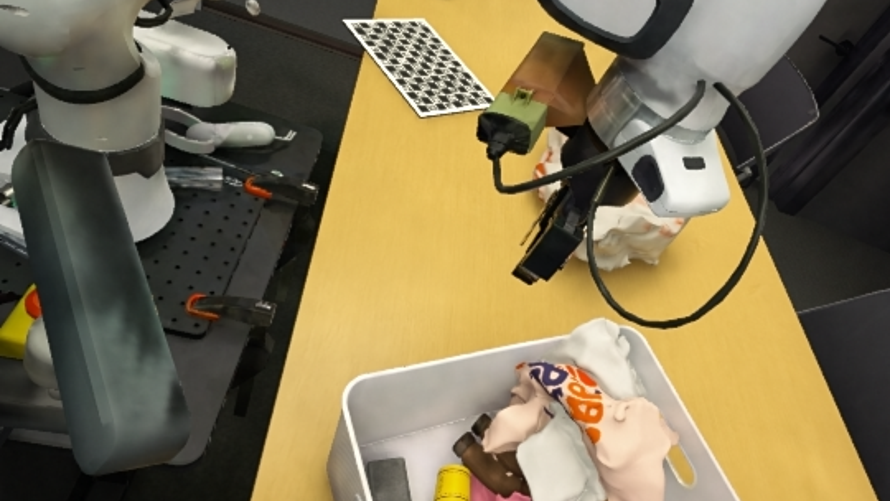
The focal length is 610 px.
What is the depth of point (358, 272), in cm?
85.7
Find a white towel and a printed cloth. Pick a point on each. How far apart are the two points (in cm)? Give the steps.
White towel: at (552, 454), depth ≈ 65.3 cm
Printed cloth: at (617, 449), depth ≈ 62.7 cm
Gap in the image plane ≈ 6.7 cm
Depth gap = 65.3 − 62.7 = 2.6 cm
Distance = √(gap in the image plane² + depth gap²) = √(6.7² + 2.6²) = 7.2 cm
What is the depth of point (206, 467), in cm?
151.1
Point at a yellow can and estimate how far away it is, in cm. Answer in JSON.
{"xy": [455, 483], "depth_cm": 66.6}
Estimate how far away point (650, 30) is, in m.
0.36
